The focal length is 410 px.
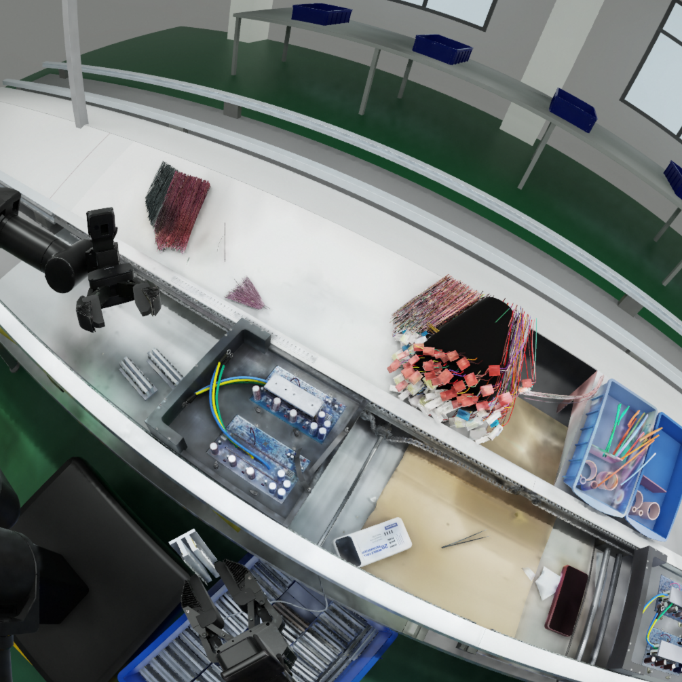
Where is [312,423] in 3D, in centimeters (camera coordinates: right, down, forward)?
(-5.2, 14.9, 72.9)

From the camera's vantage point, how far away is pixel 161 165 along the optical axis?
1.079 meters

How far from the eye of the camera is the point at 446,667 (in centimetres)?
106.6

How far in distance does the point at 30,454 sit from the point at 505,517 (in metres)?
1.659

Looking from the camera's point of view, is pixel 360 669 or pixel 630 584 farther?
pixel 360 669

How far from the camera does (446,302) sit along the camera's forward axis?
90.0cm

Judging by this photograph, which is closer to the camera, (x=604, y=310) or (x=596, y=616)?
(x=596, y=616)

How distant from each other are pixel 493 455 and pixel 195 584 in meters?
0.610

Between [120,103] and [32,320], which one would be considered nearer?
[32,320]

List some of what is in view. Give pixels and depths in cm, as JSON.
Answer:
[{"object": "dark grey tray", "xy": [251, 355], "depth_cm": 82.7}, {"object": "white power bank", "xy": [370, 543], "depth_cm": 71.0}]

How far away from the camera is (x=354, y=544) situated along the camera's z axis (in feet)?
2.308

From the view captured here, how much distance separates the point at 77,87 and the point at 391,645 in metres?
2.244

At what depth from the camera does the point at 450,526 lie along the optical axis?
780mm

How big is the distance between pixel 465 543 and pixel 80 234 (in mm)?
1260

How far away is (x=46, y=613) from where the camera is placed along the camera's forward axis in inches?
26.26

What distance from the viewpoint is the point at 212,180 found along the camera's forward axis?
1.074m

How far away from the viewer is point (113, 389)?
2.741 ft

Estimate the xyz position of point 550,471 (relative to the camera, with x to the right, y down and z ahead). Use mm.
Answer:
(524, 323, 896)
